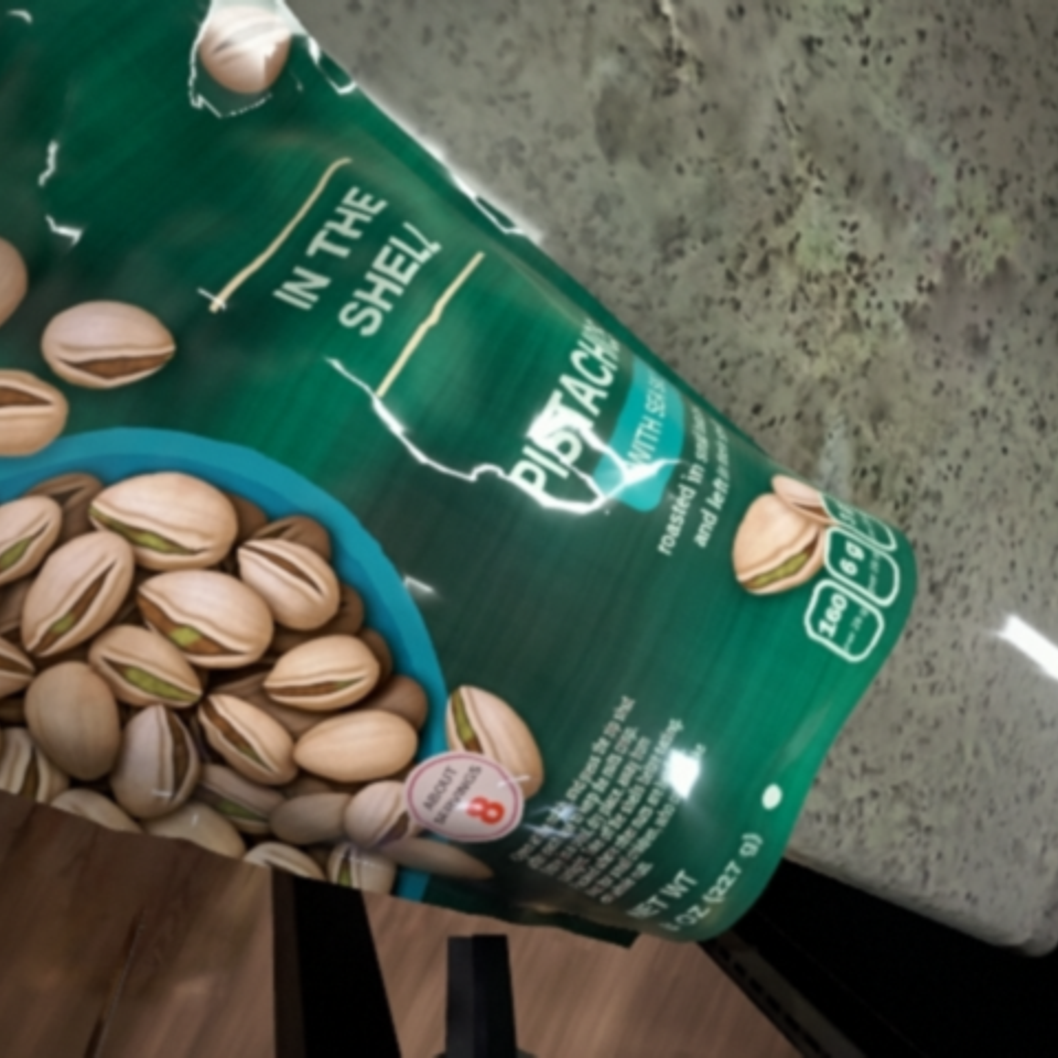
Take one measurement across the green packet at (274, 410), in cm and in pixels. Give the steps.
Physical size ≈ 13.4 cm
Endpoints: (62, 808), (417, 143)
Size in pixels = sqrt((417 - 62)^2 + (808 - 143)^2) = 754 px
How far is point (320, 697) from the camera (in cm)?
8.4
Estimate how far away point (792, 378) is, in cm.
15.8
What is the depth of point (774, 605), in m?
0.09
